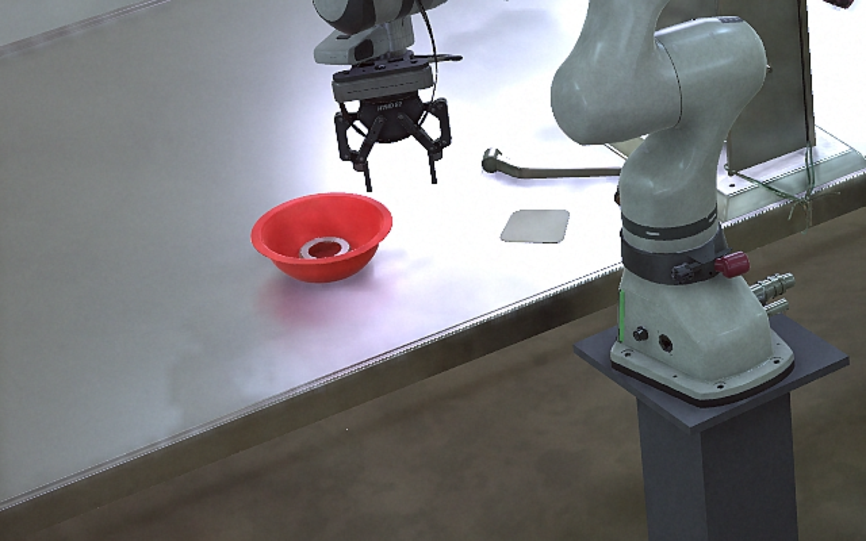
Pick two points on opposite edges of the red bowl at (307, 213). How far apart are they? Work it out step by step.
Actual span ≈ 17.1 cm
Edges: (254, 246), (390, 229)
Apparent span = √((390 - 254)² + (246 - 229)²) = 137 px
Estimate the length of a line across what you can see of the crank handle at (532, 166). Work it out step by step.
Actual span ≈ 15.9 cm
Edges: (483, 159), (601, 177)
Apparent span = √((601 - 483)² + (177 - 159)²) = 119 px
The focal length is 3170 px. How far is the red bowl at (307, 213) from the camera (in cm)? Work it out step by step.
Distance = focal length · actual span / apparent span = 3170 · 17.1 / 137 = 395.7 cm
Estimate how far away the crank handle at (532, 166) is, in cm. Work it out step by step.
Distance = focal length · actual span / apparent span = 3170 · 15.9 / 119 = 423.6 cm
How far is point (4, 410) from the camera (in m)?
3.770
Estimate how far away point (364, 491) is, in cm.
496.2
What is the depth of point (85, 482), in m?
3.622
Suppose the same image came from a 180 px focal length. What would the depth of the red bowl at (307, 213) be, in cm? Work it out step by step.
Distance = focal length · actual span / apparent span = 180 · 17.1 / 137 = 22.5 cm
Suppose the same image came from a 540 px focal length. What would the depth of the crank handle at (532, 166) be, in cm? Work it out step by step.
Distance = focal length · actual span / apparent span = 540 · 15.9 / 119 = 72.2 cm
